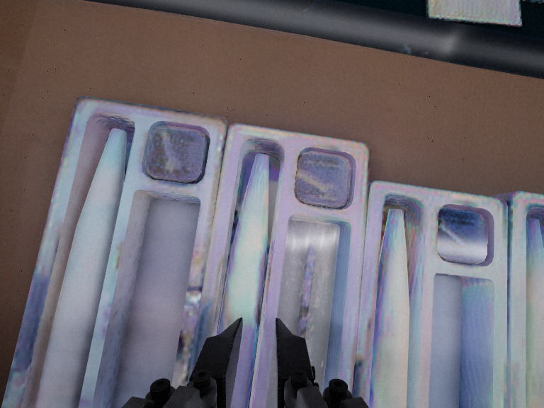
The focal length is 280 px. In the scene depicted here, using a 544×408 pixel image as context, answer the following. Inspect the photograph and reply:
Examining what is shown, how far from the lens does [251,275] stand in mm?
189

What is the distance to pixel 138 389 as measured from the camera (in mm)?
200

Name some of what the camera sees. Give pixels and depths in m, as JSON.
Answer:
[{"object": "rounded square block", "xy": [453, 239], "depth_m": 0.206}]

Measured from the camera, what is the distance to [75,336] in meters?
0.176

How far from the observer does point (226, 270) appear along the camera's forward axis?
0.213 m

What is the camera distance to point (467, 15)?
0.280 meters

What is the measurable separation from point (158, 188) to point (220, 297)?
3.51 inches

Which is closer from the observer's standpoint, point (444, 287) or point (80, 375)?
point (80, 375)

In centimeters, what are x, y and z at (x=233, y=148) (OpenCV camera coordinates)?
(-2.8, -4.0, 20.0)

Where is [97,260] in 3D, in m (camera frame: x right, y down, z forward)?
(-0.116, 0.037, 0.185)

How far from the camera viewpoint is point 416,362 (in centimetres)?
19.2

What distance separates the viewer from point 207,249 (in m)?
0.189

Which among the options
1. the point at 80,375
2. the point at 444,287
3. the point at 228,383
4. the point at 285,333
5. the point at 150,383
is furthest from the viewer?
the point at 444,287

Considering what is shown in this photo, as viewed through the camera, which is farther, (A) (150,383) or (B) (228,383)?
(A) (150,383)

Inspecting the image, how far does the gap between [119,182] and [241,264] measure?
0.347 ft

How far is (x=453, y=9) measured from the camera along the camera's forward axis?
0.279 m

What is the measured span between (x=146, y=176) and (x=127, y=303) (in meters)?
0.093

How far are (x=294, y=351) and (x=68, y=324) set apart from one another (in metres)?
0.150
